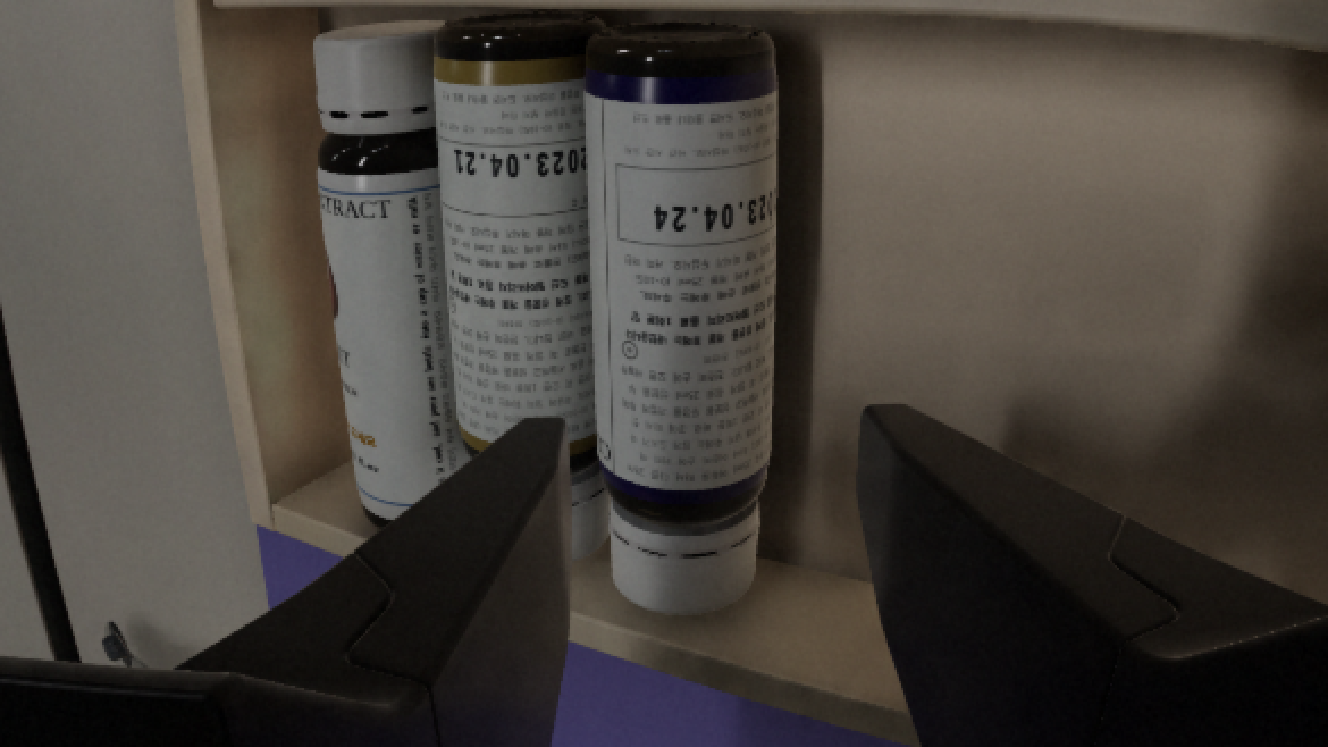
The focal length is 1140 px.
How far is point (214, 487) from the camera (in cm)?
24.6
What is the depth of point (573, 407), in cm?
15.5
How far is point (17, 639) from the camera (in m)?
0.347
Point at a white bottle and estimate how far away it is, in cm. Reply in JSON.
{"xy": [700, 234], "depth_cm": 13.3}
